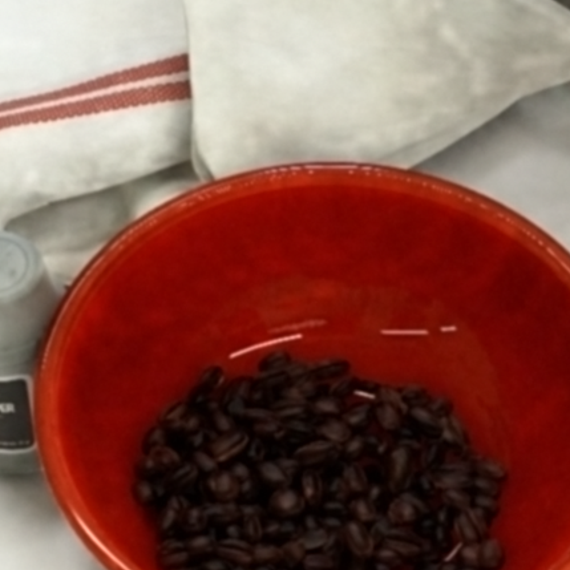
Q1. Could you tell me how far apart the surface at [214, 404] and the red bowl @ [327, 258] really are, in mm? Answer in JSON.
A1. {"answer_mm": 56}

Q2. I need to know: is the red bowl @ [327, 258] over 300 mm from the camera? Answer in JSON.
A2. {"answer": true}

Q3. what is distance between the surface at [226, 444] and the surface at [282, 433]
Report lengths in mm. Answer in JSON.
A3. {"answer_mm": 17}

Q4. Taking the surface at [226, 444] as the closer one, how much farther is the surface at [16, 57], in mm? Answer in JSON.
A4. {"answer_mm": 94}

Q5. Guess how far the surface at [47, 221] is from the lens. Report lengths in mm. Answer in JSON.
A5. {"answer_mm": 584}

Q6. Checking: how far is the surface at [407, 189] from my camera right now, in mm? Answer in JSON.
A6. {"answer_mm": 540}

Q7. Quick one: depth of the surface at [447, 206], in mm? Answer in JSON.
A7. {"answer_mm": 539}

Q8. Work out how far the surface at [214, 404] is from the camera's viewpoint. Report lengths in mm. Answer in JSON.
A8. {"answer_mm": 543}

